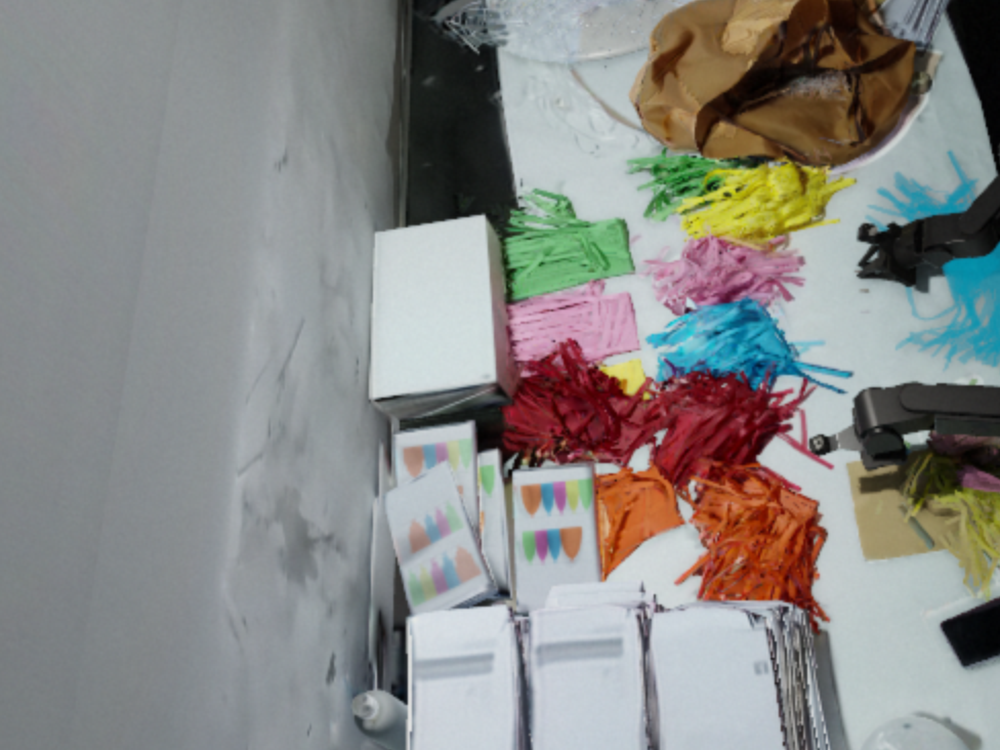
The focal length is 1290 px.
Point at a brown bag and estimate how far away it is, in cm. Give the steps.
Location: (742, 99)
Edge pixels: (647, 57), (913, 73)
Apparent size = √((913 − 647)² + (73 − 57)²) = 266 px
Real size ≈ 50.4 cm
Depth = focal length × real size ÷ apparent size = 1290 × 50.4 ÷ 266 = 244.4 cm
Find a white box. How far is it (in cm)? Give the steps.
Location: (457, 285)
Edge pixels: (431, 223), (443, 413)
Apparent size = √((443 − 431)² + (413 − 223)²) = 190 px
Real size ≈ 36.2 cm
Depth = focal length × real size ÷ apparent size = 1290 × 36.2 ÷ 190 = 245.8 cm
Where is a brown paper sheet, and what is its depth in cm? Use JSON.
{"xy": [873, 484], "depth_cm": 213.9}
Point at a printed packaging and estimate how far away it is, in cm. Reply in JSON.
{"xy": [449, 447], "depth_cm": 227.5}
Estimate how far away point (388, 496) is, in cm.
224.3
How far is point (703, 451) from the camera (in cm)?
219.8
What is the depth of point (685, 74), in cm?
241.2
